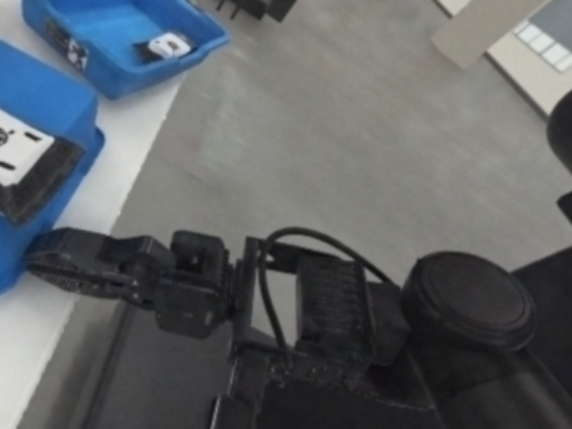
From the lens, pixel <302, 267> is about 333 mm away.
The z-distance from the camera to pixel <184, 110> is 1847 mm.
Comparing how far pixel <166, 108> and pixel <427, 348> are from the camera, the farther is pixel <166, 108>.
